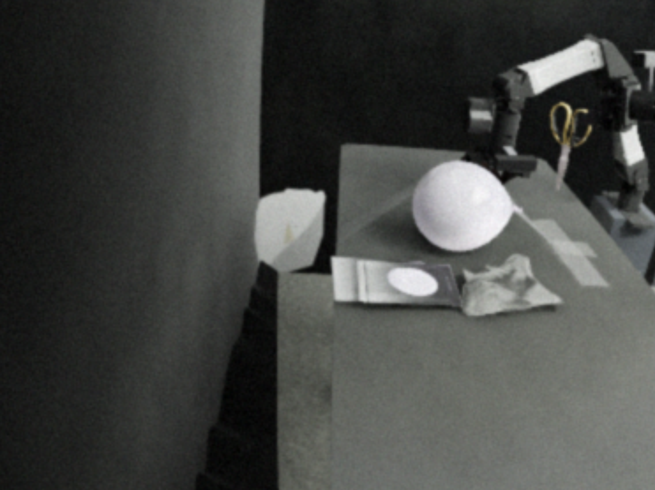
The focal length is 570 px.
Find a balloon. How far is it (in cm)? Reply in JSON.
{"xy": [474, 210], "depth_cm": 98.5}
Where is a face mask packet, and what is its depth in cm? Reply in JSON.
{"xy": [428, 288], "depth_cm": 91.9}
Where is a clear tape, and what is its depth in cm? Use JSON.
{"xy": [578, 267], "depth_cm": 106.3}
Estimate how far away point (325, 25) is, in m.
2.023
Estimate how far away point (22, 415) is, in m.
0.484
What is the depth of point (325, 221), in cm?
239.7
